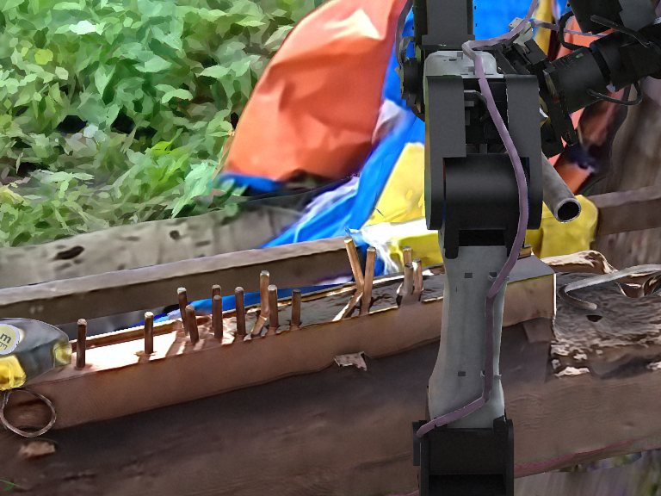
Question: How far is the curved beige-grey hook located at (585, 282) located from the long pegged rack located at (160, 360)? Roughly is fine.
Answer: That's roughly 48 centimetres.

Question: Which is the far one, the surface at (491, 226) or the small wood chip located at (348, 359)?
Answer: My answer is the small wood chip located at (348, 359).

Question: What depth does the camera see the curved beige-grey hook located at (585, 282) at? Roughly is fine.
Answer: The camera is 251 centimetres from the curved beige-grey hook located at (585, 282).

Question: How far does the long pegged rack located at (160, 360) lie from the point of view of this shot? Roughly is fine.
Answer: 230 centimetres from the camera.

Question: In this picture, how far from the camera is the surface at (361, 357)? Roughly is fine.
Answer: The depth is 237 centimetres.

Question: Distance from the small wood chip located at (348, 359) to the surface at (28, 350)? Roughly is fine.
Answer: Looks like 33 centimetres.

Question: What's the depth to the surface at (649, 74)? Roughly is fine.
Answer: The camera is 240 centimetres from the surface at (649, 74).

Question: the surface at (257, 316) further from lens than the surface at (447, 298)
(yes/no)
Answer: yes

